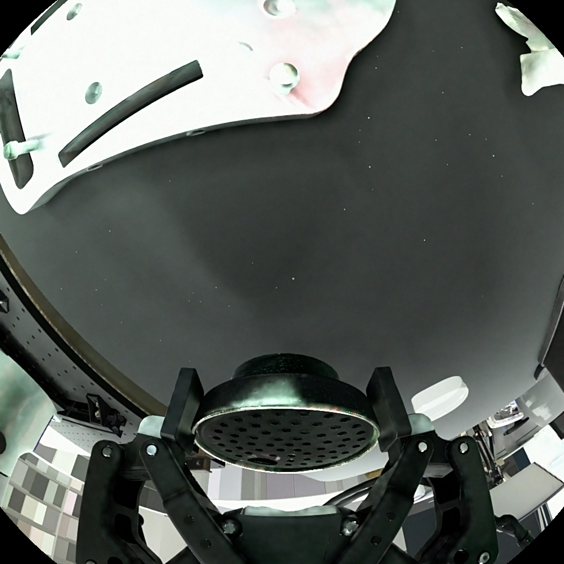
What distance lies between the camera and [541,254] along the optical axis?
0.514ft

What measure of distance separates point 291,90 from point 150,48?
2.87 inches

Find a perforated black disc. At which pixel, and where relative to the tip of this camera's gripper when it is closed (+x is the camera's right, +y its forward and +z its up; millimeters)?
(225, 439), offset (-29, -23, -33)

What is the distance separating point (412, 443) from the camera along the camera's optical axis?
0.228 ft

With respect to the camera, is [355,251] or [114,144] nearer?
[114,144]

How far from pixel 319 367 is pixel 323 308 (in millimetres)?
69

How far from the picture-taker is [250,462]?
119 mm

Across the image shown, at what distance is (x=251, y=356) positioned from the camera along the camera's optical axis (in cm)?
20.1

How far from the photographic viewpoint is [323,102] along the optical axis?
0.291 ft

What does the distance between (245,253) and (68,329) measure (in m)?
0.24

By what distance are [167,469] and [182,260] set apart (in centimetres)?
12.3

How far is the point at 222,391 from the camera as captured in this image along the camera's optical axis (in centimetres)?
8.9

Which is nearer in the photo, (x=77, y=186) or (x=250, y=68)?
(x=250, y=68)

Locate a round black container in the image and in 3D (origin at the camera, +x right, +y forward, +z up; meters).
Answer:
(261, 383), at (-0.008, 0.086, -0.037)

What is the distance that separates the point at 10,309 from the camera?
163mm

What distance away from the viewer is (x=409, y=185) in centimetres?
13.1

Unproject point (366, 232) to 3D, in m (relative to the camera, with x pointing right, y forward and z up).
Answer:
(0.053, 0.147, 0.031)

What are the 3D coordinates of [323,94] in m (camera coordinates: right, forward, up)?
(0.018, 0.087, 0.082)

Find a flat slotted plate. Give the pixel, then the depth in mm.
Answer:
(286, 68), 63 mm

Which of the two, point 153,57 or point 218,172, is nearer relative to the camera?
point 153,57
